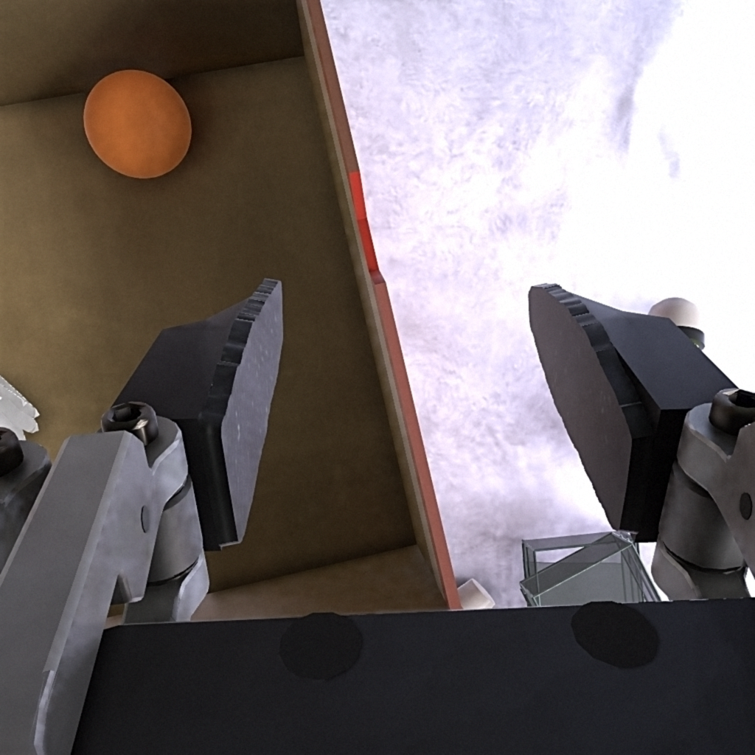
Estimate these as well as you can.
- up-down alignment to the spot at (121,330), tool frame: 0.066 m down
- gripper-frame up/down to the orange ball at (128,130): 0.013 m up
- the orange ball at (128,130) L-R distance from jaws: 0.096 m to the left
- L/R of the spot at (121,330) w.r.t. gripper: Left
